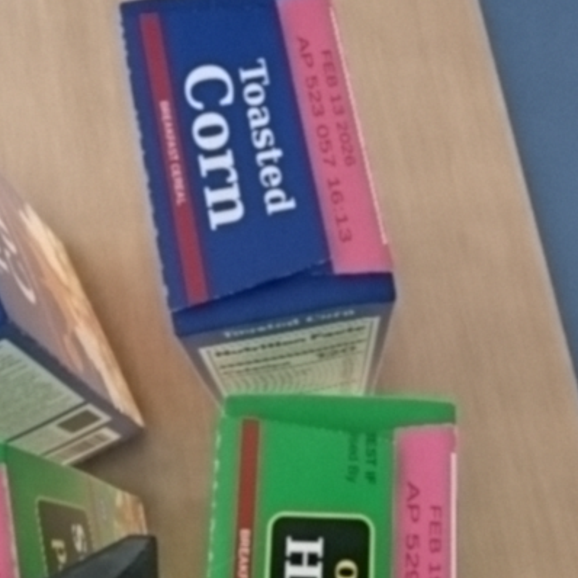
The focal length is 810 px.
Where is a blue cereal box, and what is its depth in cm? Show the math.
Location: (272, 321)
Edge pixels: (151, 214), (373, 177)
Apparent size = √((373 - 151)² + (214 - 177)²) = 225 px
Real size ≈ 4.4 cm
Depth = focal length · real size / apparent size = 810 · 4.4 / 225 = 15.8 cm
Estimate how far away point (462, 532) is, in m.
0.262
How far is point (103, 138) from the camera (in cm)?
28.9
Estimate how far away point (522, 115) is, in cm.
34.3
